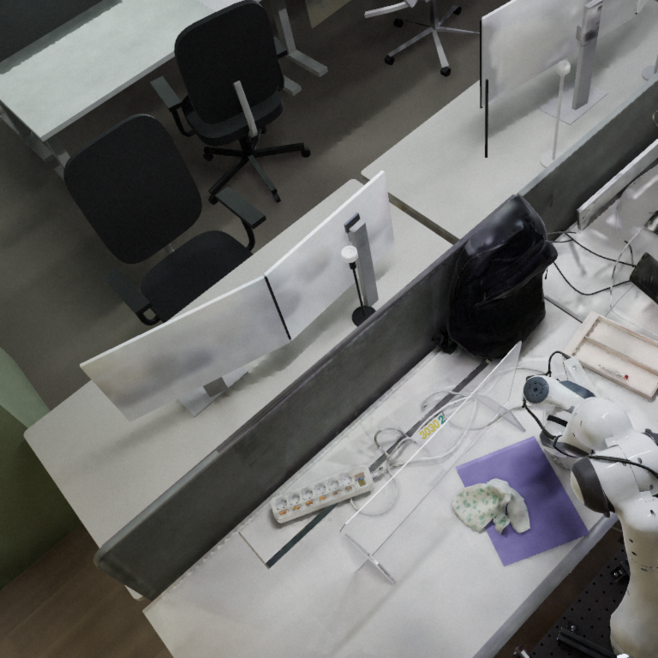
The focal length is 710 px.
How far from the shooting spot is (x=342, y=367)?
2017mm

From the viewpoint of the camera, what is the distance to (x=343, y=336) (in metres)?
2.46

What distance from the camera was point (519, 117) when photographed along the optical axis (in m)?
2.91

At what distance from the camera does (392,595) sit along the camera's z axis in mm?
1959

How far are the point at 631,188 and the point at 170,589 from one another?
6.892ft

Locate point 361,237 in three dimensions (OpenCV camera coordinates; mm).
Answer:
(103, -286, 2224)

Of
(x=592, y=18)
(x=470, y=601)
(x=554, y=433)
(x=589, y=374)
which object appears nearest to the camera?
(x=554, y=433)

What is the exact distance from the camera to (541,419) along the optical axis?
7.120 ft

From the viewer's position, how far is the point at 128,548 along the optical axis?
1.81m

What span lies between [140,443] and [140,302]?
2.028 ft

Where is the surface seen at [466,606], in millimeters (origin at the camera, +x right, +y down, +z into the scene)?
(371, 747, 1912)

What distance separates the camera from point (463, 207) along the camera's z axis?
269.5 cm

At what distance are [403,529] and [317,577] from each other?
0.28 metres

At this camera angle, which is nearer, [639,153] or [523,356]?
[523,356]

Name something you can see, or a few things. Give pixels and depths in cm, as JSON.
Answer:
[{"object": "black backpack", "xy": [503, 289], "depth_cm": 203.2}, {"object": "purple mat", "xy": [553, 514], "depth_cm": 200.4}, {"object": "divided tray", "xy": [616, 347], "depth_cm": 226.0}, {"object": "white power strip", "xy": [295, 498], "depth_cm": 214.0}, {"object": "green patterned cloth", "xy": [481, 505], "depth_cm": 201.8}]

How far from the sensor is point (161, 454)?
2327 mm

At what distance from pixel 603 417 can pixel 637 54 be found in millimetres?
2197

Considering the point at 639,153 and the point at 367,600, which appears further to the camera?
the point at 639,153
